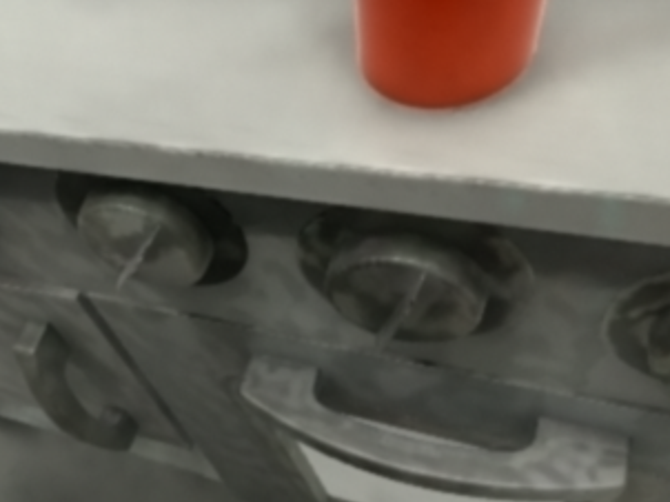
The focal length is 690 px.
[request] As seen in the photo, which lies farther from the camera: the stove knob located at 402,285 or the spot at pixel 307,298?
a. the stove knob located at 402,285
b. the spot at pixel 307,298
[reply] b.
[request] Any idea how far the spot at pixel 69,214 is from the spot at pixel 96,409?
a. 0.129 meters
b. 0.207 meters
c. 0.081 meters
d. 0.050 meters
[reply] b.
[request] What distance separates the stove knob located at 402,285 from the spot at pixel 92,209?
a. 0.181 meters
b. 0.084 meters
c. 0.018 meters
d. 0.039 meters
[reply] b.
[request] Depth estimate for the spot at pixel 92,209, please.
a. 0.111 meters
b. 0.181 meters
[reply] b.
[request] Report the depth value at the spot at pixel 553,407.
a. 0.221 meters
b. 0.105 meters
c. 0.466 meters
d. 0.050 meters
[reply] a.
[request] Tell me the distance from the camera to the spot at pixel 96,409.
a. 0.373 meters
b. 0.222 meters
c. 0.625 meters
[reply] a.
